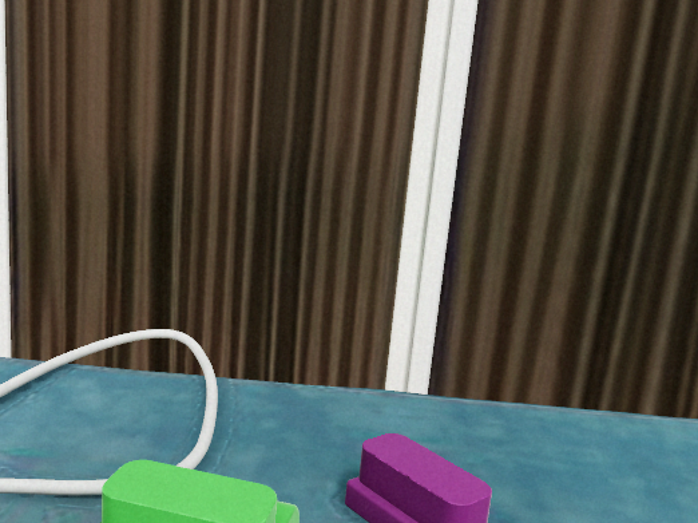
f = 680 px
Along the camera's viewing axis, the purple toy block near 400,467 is 29.2 centimeters out.
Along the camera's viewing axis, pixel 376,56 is 74.0 centimeters out.
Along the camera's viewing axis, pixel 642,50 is 65.7 centimeters out.
